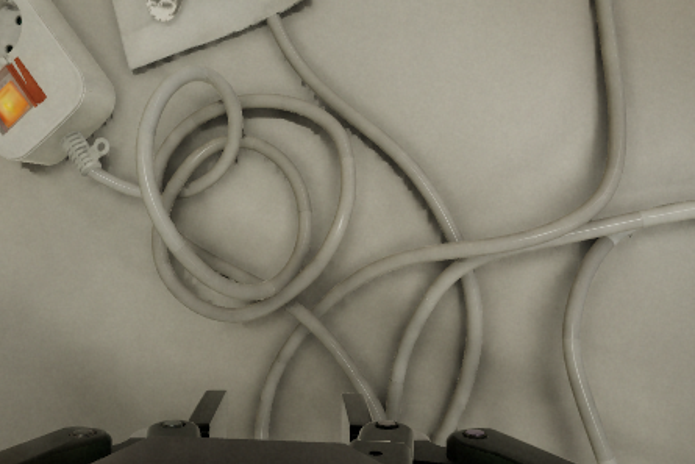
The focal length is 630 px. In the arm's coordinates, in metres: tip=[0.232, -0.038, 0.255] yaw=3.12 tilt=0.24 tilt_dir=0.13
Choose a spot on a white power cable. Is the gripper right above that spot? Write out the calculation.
White power cable: at (469, 258)
Spot straight below the gripper: (371, 326)
Gap right in the image ≈ 0.054 m
Gap up in the image ≈ 0.042 m
Image right, in the arm's axes = (cos(yaw), sin(yaw)) = (cos(3.12), sin(3.12)) = (-1.000, 0.022)
Image up, in the arm's axes = (-sin(yaw), cos(yaw)) = (-0.022, -1.000)
Move = gap right * image right + gap up * image up = 0.054 * (-1.000, 0.022) + 0.042 * (-0.022, -1.000) = (-0.055, -0.041) m
Target = tip + move = (0.232, -0.038) + (-0.055, -0.041) = (0.177, -0.079) m
Distance to move = sqrt((-0.055)^2 + (-0.041)^2) = 0.069 m
Lined up (within 0.02 m)? 0.069 >= 0.02, so no
